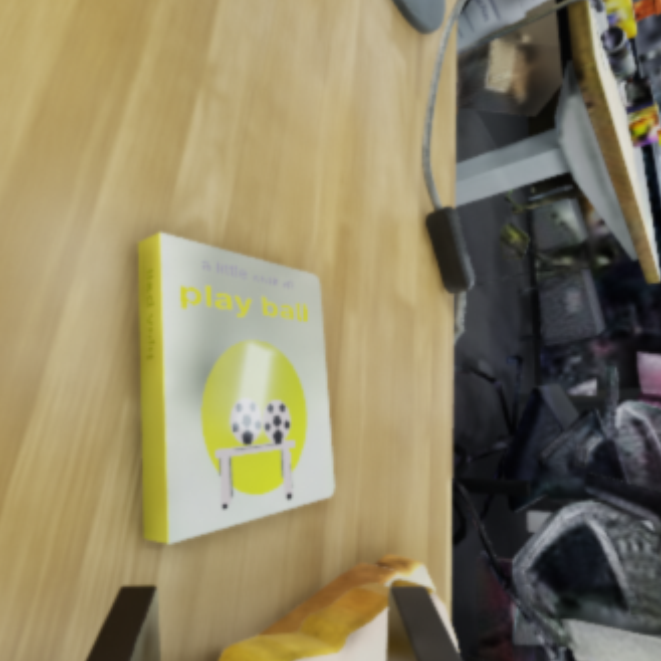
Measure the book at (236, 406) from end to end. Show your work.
Real size ≈ 9.9 cm
Edge pixels: (234, 253), (239, 524)
Size in pixels = sqrt((239 - 234)^2 + (524 - 253)^2) = 271 px
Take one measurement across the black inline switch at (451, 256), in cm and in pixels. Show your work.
Real size ≈ 6.3 cm
Edge pixels: (438, 209), (461, 292)
Size in pixels = sqrt((461 - 438)^2 + (292 - 209)^2) = 86 px
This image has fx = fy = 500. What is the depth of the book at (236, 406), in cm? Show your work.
Depth = focal length * real size / size in pixels = 500 * 9.9 / 271 = 18.3 cm
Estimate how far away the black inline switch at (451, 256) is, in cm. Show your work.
Depth = focal length * real size / size in pixels = 500 * 6.3 / 86 = 36.6 cm
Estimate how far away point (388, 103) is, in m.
0.347
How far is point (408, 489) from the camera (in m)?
0.293
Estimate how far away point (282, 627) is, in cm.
19.1
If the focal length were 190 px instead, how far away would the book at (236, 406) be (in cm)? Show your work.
Depth = focal length * real size / size in pixels = 190 * 9.9 / 271 = 6.9 cm
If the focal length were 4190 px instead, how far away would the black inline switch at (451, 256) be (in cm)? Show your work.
Depth = focal length * real size / size in pixels = 4190 * 6.3 / 86 = 306.9 cm
